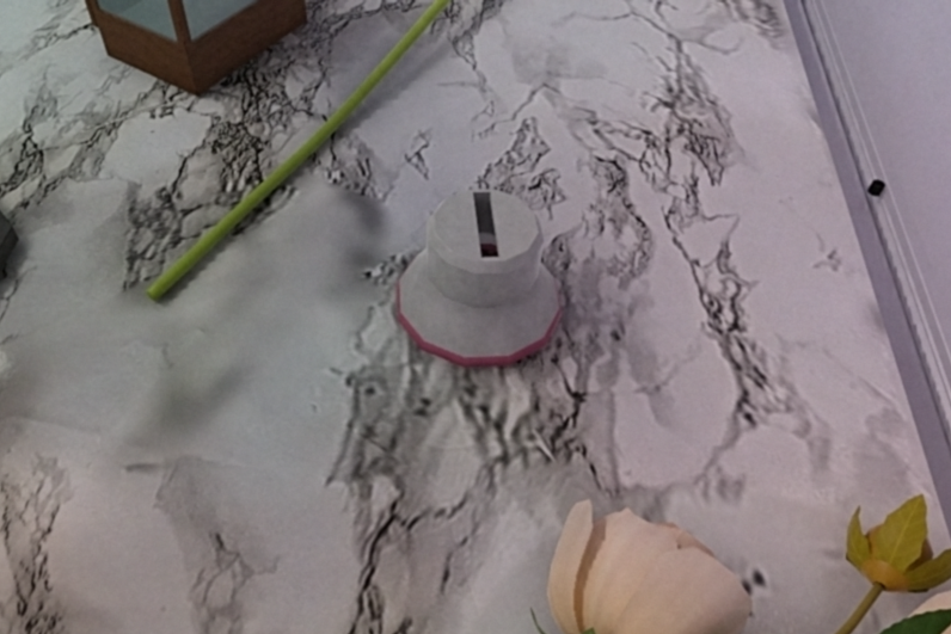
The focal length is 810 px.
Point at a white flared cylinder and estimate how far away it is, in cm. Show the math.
Location: (498, 309)
Endpoints: (448, 360), (525, 204)
Span in the image = √((525 - 448)² + (360 - 204)²) = 174 px
Real span ≈ 6.8 cm
Depth = focal length × real span / span in the image = 810 × 6.8 / 174 = 31.7 cm
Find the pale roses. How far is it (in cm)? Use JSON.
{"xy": [657, 622], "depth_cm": 20.7}
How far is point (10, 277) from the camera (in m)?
0.33
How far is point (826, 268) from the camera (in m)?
0.37
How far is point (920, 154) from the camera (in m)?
0.42
